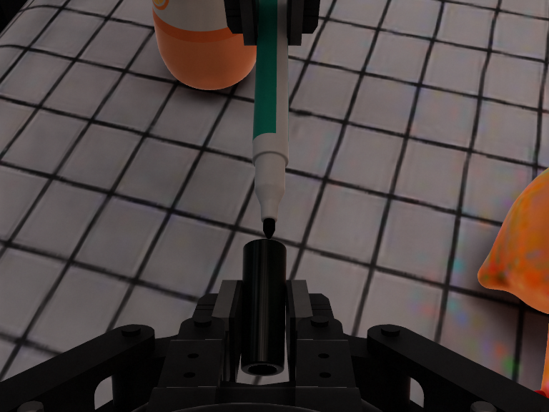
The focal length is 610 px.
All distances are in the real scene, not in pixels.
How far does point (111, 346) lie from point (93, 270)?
0.578ft

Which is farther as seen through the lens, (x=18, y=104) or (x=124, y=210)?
(x=18, y=104)

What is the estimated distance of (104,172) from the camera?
0.357 meters

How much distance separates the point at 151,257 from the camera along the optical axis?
32.3 cm

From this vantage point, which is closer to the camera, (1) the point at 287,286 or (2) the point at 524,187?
(1) the point at 287,286

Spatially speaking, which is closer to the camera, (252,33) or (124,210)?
(252,33)

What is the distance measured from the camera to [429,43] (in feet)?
1.388

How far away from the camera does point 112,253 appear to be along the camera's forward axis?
0.325 m

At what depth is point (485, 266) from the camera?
0.293 meters

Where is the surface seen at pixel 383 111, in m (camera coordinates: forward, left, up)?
(0.385, -0.069, 0.059)

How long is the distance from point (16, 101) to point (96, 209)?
0.357 ft

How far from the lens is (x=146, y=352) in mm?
156

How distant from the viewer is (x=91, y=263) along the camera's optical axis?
1.054 ft

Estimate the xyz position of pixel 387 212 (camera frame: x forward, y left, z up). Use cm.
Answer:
(33.9, -6.3, -0.4)

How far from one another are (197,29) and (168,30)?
2.0 centimetres

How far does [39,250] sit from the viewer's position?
326mm

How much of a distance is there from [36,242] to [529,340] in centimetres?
25.8
